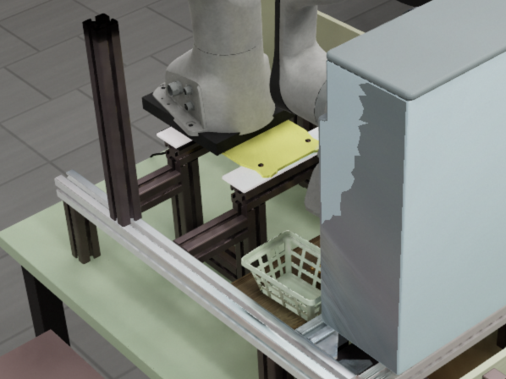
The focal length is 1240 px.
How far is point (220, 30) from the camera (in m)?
1.914
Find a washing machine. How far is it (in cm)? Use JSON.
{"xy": [496, 59], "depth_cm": 147.1}
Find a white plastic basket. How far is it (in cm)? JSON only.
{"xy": [287, 295], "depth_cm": 182.3}
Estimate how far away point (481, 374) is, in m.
1.323
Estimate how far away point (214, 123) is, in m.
2.009
